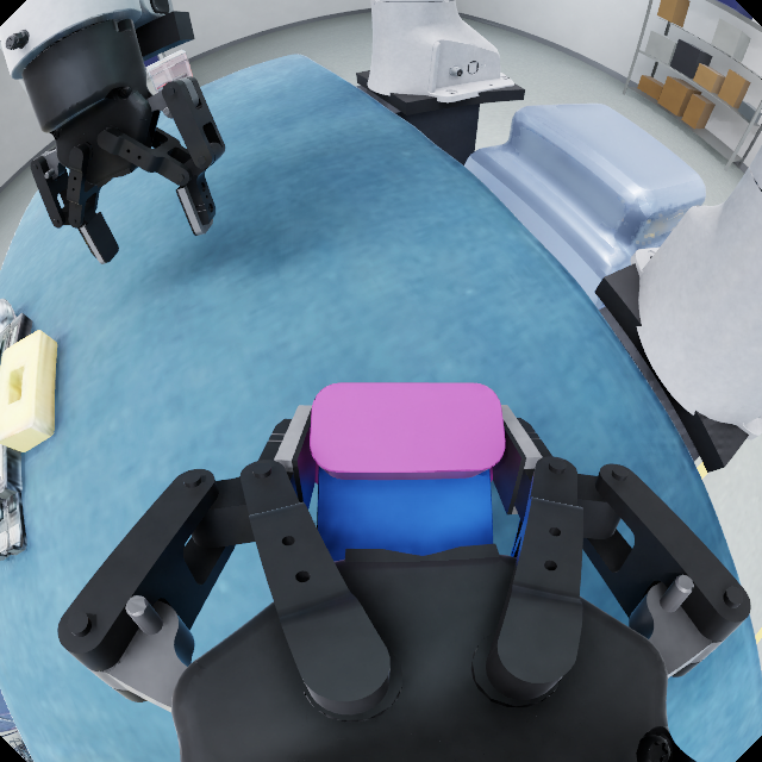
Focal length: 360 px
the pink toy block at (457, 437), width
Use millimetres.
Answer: roughly 31 mm
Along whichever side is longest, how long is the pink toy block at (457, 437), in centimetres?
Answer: 6 cm end to end.
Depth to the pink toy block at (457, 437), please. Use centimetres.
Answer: That's 10 cm.
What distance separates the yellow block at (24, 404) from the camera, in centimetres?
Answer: That's 21 cm.
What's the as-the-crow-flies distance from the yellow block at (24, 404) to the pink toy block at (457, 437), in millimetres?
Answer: It comes to 361 mm.
